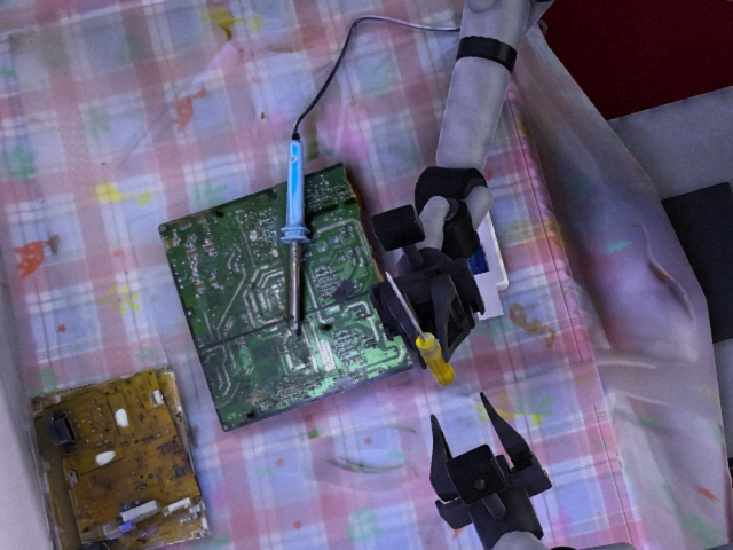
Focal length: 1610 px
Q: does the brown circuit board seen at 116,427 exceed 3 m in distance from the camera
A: no
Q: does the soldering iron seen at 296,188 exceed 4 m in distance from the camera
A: no
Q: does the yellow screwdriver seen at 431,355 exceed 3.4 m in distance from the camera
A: no
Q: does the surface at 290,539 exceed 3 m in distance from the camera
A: no
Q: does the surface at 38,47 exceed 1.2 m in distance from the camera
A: yes
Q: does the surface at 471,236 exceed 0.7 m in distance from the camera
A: yes
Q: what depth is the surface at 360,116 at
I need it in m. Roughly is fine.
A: Somewhere near 1.9 m.
